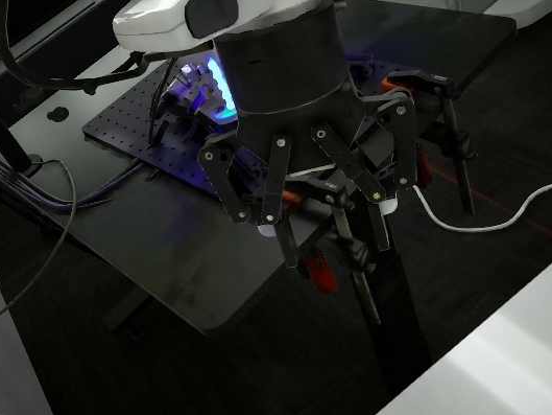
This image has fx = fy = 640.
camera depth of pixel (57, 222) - 894 mm
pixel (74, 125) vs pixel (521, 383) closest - pixel (521, 383)
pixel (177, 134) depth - 924 mm
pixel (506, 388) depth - 446 mm
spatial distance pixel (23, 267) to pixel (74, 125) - 1256 mm
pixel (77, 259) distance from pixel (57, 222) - 1258 mm
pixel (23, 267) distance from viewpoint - 2156 mm
